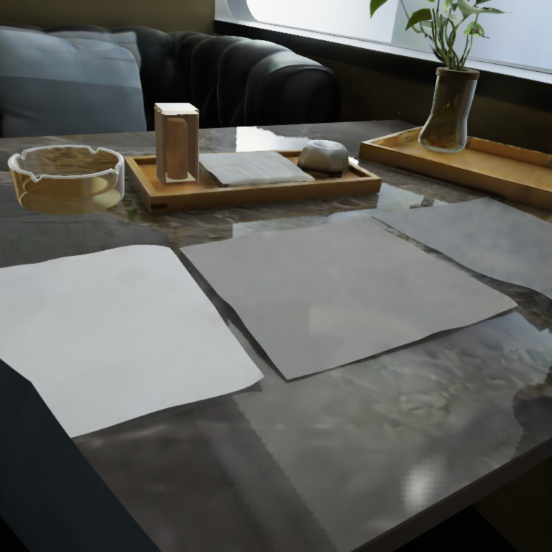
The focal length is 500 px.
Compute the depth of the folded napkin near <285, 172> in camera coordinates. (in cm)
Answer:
The folded napkin near <285, 172> appears at a camera distance of 57.4 cm.
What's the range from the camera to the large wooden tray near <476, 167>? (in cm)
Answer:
From the viewpoint of this photo, the large wooden tray near <476, 167> is 73.9 cm away.
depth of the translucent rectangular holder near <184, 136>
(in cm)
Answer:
The z-distance from the camera to the translucent rectangular holder near <184, 136> is 52.5 cm.
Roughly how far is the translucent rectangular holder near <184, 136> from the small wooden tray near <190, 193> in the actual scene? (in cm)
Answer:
The vector from the translucent rectangular holder near <184, 136> to the small wooden tray near <190, 193> has a length of 6.8 cm.
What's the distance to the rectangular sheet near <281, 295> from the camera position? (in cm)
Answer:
The distance between the camera and the rectangular sheet near <281, 295> comes out to 37.3 cm.
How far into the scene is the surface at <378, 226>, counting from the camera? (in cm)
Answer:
The surface at <378, 226> appears at a camera distance of 52.0 cm.
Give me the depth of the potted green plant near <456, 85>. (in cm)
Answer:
The potted green plant near <456, 85> has a depth from the camera of 75.2 cm.
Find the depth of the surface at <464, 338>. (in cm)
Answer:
The surface at <464, 338> sits 35.1 cm from the camera.
